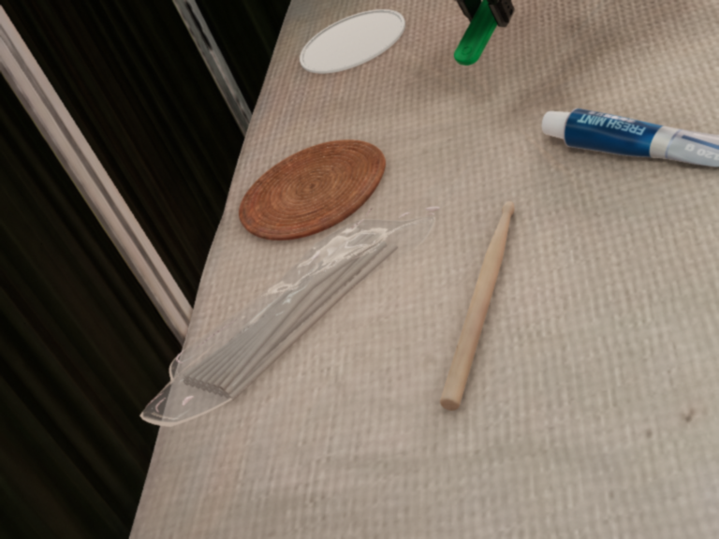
The camera's distance to the light wooden stick seen at (472, 342) comes out to 80 centimeters.
The flat round disc seen at (386, 24) sits 133 centimeters from the camera.
Measured from the camera, the brown round woven coaster seen at (287, 206) sits behind the point at (468, 360) by 28 centimeters.
A straight line from the brown round woven coaster seen at (287, 206) to the light wooden stick seen at (472, 342) would be 33 centimeters long.
The estimated depth of the point at (218, 63) from the camera is 158 centimeters.
Seen from the camera, the point at (123, 367) lies at a depth of 110 centimeters.
